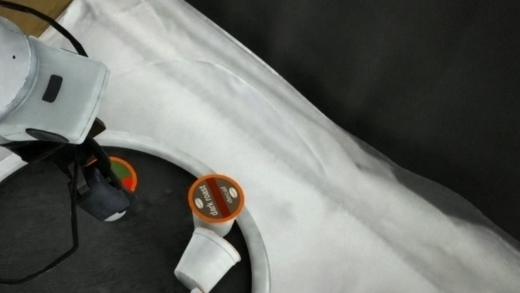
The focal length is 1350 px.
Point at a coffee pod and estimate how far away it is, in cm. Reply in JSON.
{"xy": [225, 195], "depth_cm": 120.7}
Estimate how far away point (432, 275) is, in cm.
141.3
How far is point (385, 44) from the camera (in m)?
1.336
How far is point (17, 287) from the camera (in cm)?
119.3
